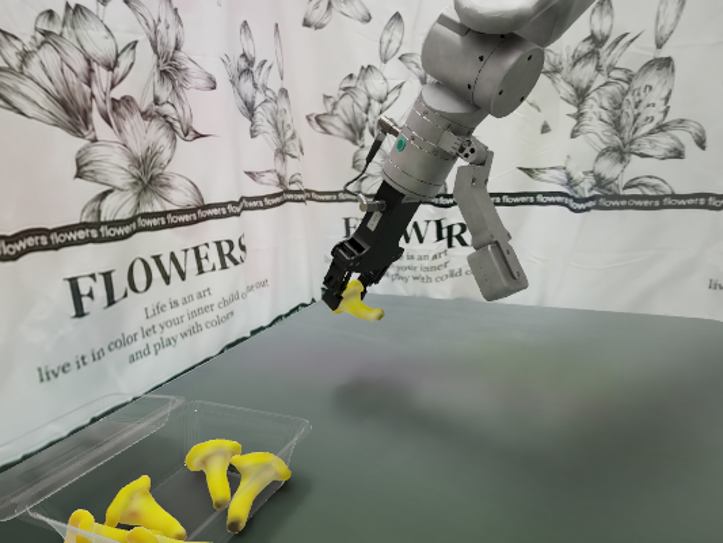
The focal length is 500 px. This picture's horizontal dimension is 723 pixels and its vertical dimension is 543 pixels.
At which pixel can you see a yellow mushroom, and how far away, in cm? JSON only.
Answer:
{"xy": [353, 295], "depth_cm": 52.4}

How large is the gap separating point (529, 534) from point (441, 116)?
312mm

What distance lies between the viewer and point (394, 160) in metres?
0.443

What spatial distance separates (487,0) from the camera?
358 millimetres

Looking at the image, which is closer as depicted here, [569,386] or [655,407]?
[655,407]

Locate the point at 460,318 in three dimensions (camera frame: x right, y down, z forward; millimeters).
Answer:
(152, 72, 773)

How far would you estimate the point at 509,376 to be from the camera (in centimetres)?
56.4

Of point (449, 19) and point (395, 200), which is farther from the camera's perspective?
point (395, 200)

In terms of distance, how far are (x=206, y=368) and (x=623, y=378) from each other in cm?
47.8

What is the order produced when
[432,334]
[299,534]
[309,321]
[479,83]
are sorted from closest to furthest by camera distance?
1. [299,534]
2. [479,83]
3. [432,334]
4. [309,321]

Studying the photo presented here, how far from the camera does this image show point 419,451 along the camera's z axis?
42.4 cm

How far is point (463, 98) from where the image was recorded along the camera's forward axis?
0.411m

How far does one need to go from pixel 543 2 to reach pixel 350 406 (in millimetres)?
386

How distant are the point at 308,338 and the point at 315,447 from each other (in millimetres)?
277

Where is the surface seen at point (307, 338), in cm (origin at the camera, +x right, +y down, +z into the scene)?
(-7.7, 9.5, 70.2)

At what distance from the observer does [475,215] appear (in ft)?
1.353

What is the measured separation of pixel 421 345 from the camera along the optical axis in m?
0.665

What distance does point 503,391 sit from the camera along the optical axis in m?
0.529
